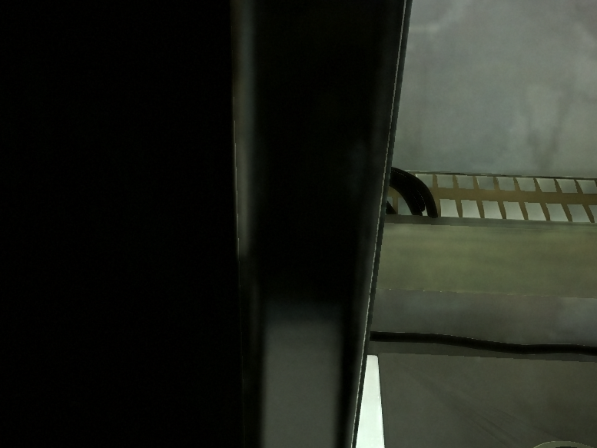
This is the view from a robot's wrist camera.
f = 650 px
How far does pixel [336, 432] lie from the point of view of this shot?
0.098m
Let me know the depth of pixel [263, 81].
0.066m
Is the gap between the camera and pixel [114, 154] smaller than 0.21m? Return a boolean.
true
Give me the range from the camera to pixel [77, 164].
0.176m
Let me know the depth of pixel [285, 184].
0.073m
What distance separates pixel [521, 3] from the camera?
0.373m
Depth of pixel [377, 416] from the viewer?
0.281m
